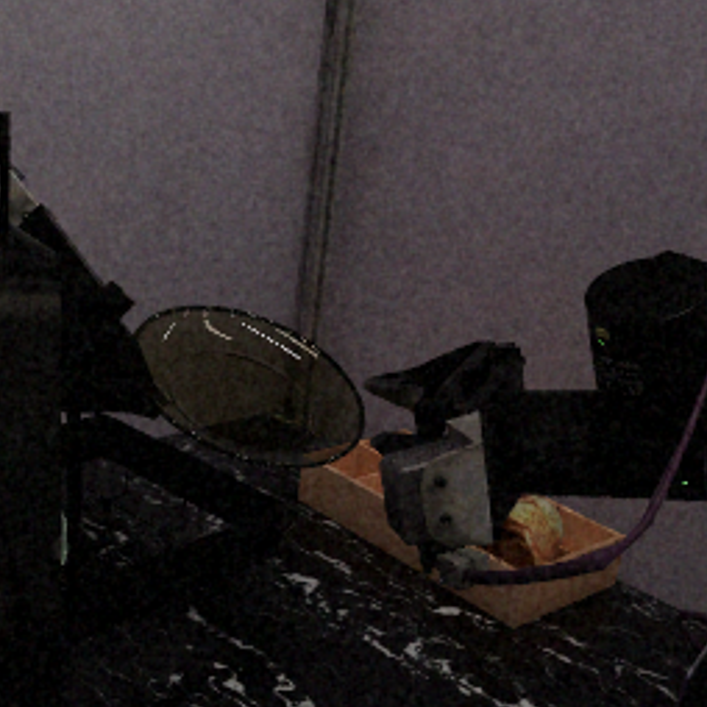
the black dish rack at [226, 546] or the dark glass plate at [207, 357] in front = dark glass plate
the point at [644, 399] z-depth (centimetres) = 55.4
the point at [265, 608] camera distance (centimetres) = 103.2
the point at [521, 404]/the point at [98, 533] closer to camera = point at [521, 404]
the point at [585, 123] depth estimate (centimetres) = 121.1
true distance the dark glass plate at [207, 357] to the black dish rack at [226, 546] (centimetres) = 29.2
